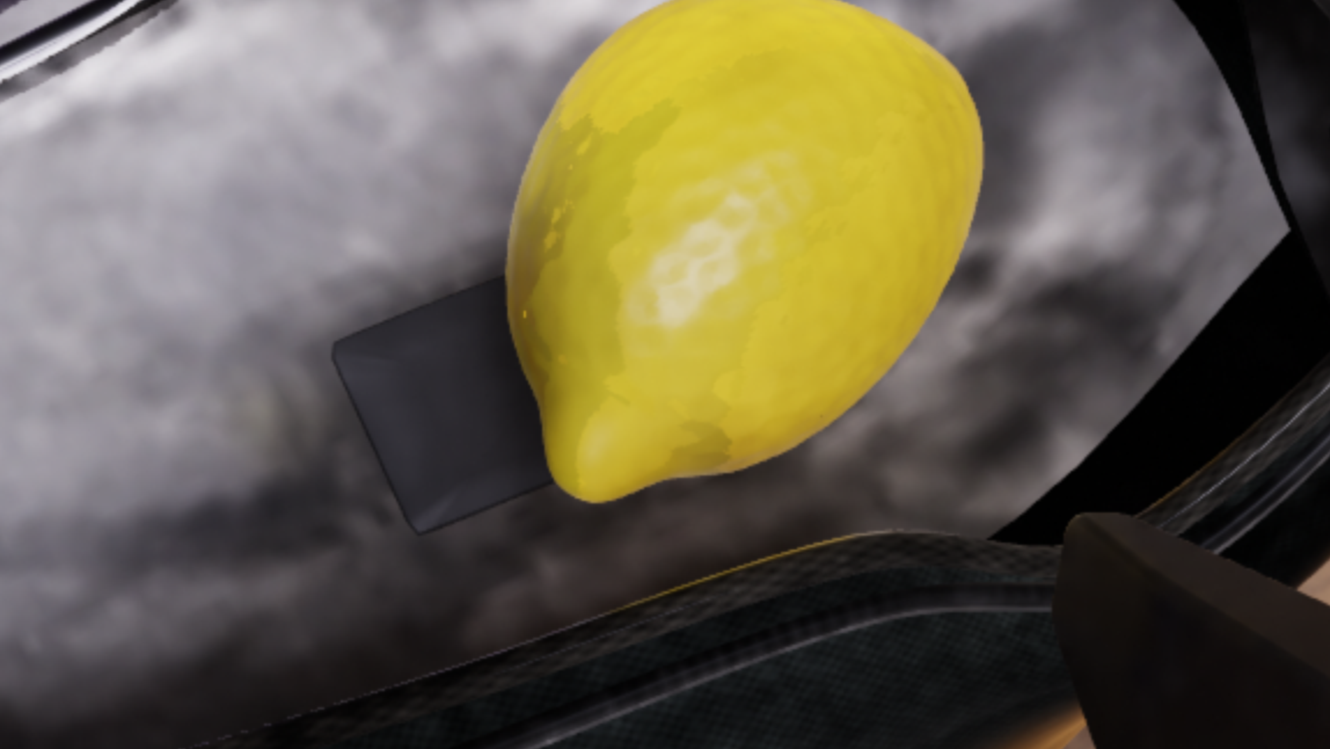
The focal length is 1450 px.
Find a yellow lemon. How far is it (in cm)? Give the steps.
Position in the image: (677, 237)
Endpoints: (506, 280), (982, 168)
Size in the image = √((982 − 506)² + (280 − 168)²) = 489 px
Real size ≈ 6.5 cm
Distance from the camera = focal length × real size / size in the image = 1450 × 6.5 / 489 = 19.3 cm
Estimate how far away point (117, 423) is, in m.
0.224
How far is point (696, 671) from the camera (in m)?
0.174
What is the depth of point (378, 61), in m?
0.234
